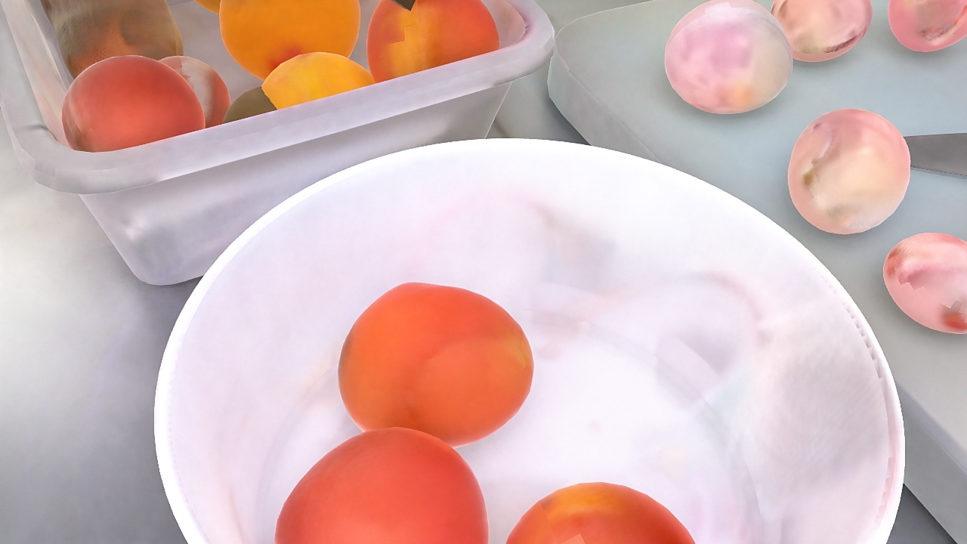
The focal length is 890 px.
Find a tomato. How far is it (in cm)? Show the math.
Position in the image: (400, 354)
Edge pixels: (342, 346), (531, 381)
Size in pixels = √((531 - 342)² + (381 - 346)²) = 192 px
Physical size ≈ 5.9 cm
Depth = focal length × physical size / size in pixels = 890 × 5.9 / 192 = 27.3 cm
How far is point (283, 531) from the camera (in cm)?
22.6
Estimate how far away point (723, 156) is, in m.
0.376
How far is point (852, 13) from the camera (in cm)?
40.8
